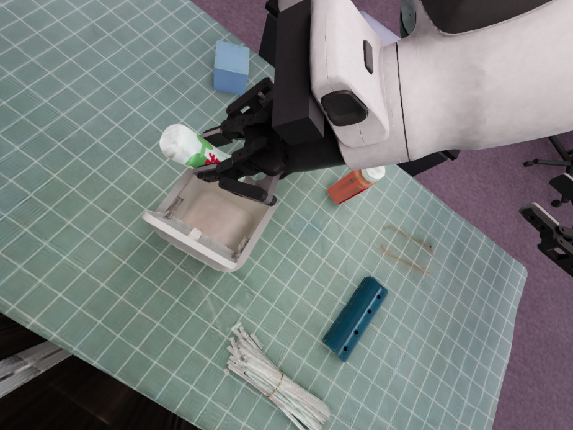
Input: Say whether the small white bottle at (180,135) sits closer to the lens than the surface at (353,172) does.
Output: yes
Input: The blue cube block at (229,63) vs the surface at (306,41): is the first one farther from the camera?
Output: yes
Input: When you look at this photo, can you tell me which of the two, the surface at (387,141) or the dark teal block at (361,298), is positioned farther away from the camera that took it?
Output: I think the dark teal block at (361,298).
Input: What's the length of the vector from the small white bottle at (180,135) to the dark teal block at (361,298)?
Output: 47.4 centimeters
Input: How do the surface at (365,307) and the surface at (348,66) compare, which is closer to the camera?
Output: The surface at (348,66) sits closer.
Input: I'm trying to tell which is farther from the camera, the surface at (414,157) or the surface at (279,143).
Output: The surface at (279,143), I'd say.
Input: I need the actual distance from the surface at (348,66) to the surface at (279,143), not the on-screen one.
Output: The distance is about 10.7 centimeters.
Input: So how far is the surface at (414,157) from the surface at (387,141)?
Output: It's about 3.0 centimeters.
